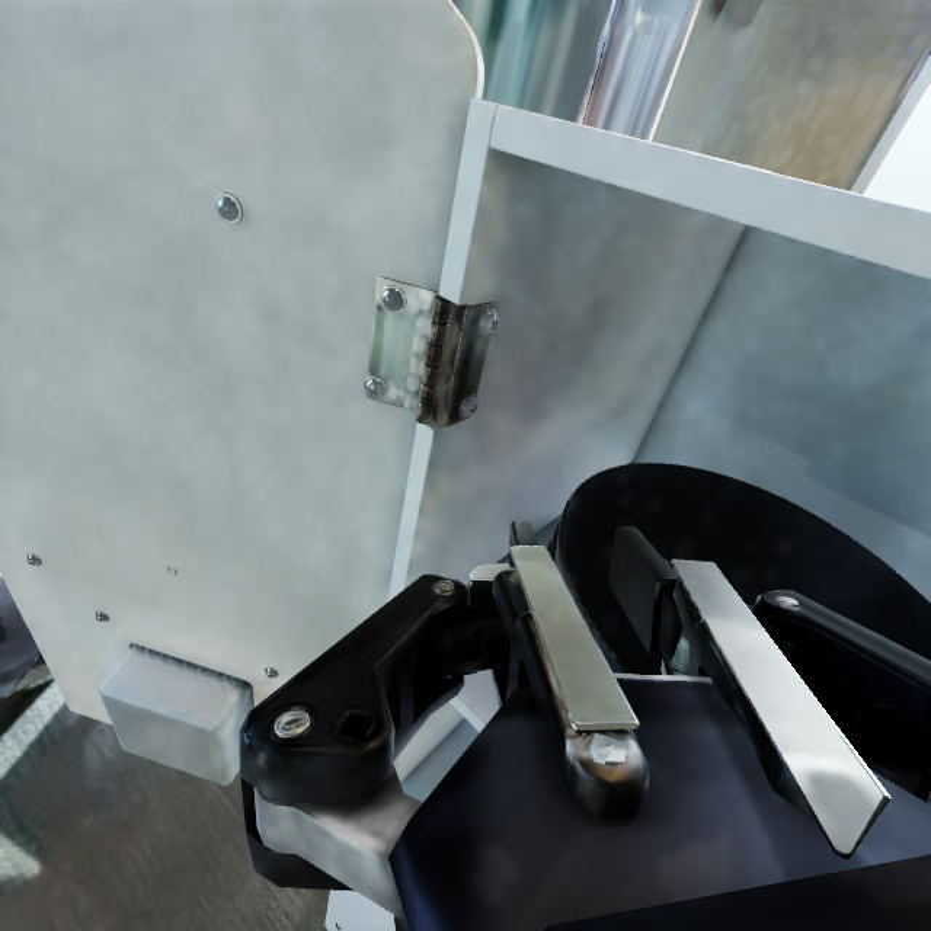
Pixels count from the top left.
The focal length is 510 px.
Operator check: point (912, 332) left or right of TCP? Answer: right
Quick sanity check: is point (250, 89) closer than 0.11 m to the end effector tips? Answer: nope
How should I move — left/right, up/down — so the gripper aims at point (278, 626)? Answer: left: 0.143 m, then down: 0.090 m
